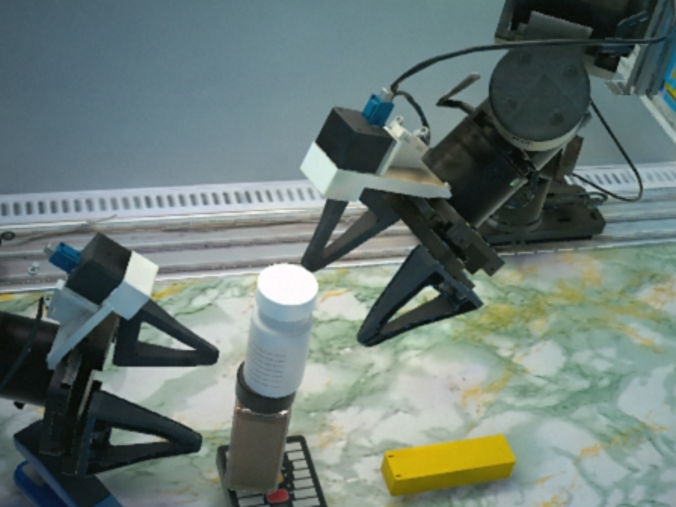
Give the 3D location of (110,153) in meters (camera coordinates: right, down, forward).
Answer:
(-0.228, -0.101, 1.153)

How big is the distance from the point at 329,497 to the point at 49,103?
55.7 centimetres

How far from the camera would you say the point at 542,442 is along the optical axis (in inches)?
37.35

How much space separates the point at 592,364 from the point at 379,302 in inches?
15.28

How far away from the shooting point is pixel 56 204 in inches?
42.61

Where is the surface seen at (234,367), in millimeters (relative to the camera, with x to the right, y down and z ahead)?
(-87, 96, 963)

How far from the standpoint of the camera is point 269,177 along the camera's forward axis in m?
1.162

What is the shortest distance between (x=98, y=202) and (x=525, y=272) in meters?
0.418

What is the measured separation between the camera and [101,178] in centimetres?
112.0

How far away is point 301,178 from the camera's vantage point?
1.168 metres

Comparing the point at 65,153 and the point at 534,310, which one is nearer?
the point at 534,310

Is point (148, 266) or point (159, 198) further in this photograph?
point (159, 198)

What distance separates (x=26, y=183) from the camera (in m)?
1.099

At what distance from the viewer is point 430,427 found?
94.4 centimetres

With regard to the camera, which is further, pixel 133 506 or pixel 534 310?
pixel 534 310

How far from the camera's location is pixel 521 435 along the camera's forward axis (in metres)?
0.952

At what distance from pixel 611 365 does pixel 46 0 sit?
0.784m
